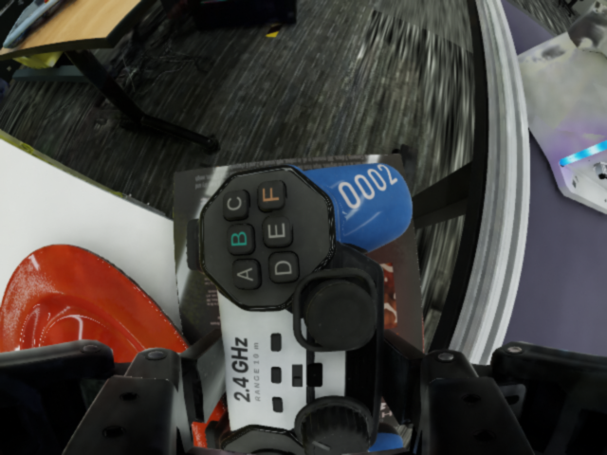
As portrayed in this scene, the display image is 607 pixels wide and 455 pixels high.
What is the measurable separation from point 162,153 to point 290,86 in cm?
59.9

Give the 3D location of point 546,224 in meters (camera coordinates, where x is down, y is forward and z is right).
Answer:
(-0.003, 0.152, 0.201)

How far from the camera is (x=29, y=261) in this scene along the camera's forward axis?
122mm

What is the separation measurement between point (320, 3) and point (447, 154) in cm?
111.4

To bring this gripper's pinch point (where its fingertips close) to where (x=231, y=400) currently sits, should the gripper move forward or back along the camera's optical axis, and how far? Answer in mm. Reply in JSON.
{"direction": "back", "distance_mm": 21}

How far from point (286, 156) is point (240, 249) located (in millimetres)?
910

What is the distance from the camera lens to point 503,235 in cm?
12.4

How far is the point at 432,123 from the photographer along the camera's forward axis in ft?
3.274

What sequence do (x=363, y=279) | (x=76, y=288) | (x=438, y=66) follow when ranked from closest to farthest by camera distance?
1. (x=363, y=279)
2. (x=76, y=288)
3. (x=438, y=66)

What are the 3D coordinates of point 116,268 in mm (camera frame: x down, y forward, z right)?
(24, 124, -108)

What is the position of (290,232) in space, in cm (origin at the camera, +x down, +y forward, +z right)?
(0.2, 7.7, -0.4)

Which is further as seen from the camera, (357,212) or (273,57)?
(273,57)

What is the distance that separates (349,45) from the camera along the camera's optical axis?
3.477ft

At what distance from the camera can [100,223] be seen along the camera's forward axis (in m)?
0.154

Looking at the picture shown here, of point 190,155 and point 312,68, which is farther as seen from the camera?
point 312,68

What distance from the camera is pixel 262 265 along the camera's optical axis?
0.259 ft

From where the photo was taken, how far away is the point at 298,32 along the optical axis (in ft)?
3.501

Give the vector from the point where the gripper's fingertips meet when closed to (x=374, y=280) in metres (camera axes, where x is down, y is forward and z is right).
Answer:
(-0.033, -0.018, 0.023)

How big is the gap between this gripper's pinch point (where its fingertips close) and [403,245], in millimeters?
83

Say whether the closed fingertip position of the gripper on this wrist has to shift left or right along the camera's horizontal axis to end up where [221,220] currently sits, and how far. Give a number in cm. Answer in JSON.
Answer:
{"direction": "left", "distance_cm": 2.6}

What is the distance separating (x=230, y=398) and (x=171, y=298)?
94 millimetres

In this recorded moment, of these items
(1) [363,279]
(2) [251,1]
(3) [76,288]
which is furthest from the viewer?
(2) [251,1]

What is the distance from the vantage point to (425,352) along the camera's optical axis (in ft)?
2.761

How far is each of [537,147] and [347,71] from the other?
1.070 metres

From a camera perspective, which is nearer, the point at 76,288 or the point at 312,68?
the point at 76,288

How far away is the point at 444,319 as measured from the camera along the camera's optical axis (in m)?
0.161

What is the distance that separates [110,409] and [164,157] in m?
1.102
